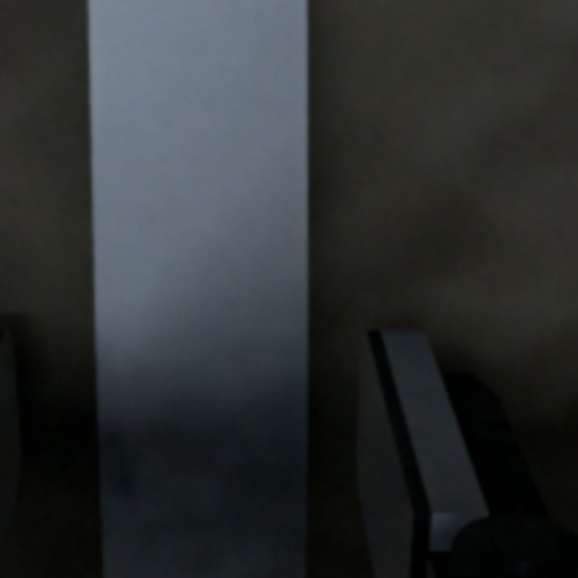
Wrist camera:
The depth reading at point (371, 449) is 136 mm.
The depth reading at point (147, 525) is 155 mm.
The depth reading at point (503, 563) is 101 mm.
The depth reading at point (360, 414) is 145 mm.
